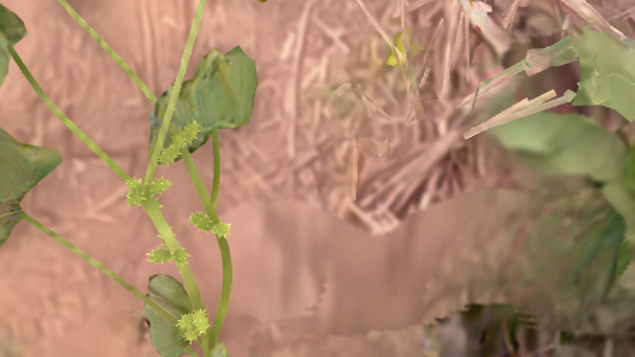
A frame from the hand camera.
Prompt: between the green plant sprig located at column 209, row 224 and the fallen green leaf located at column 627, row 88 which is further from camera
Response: the fallen green leaf

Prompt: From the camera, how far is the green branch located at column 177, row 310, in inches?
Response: approximately 12.9 in

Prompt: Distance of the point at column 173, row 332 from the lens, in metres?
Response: approximately 0.326 m

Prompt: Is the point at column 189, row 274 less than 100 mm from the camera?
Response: no

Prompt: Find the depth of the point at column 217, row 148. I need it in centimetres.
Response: approximately 33.8 cm

